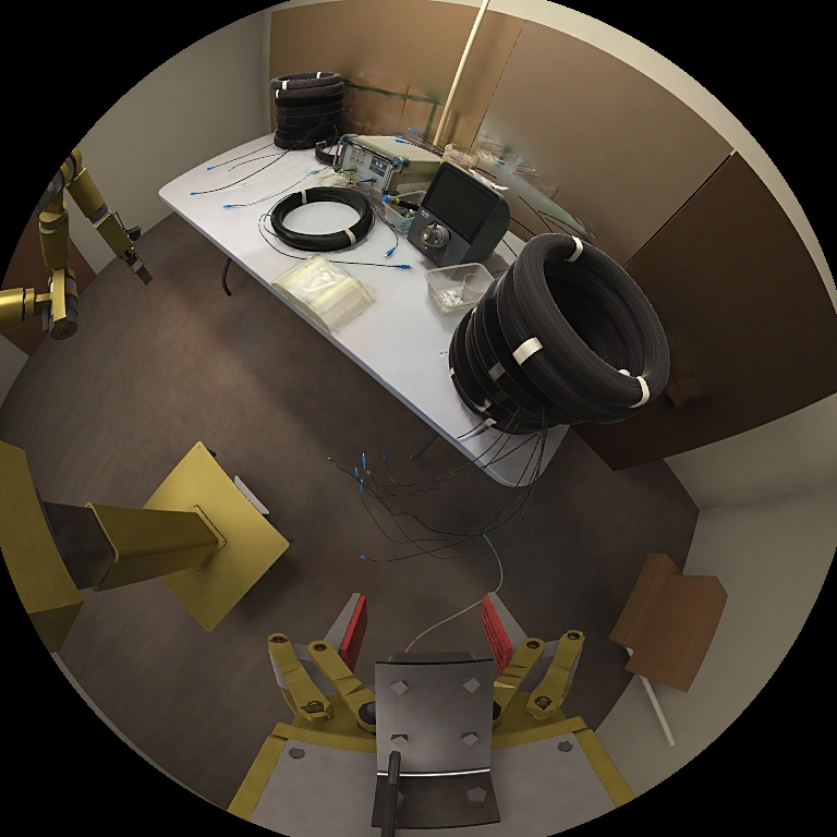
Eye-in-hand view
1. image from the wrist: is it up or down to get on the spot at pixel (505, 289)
up
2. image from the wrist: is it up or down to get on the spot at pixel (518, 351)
up
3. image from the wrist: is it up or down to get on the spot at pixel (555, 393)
up
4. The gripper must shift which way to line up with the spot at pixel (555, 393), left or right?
right
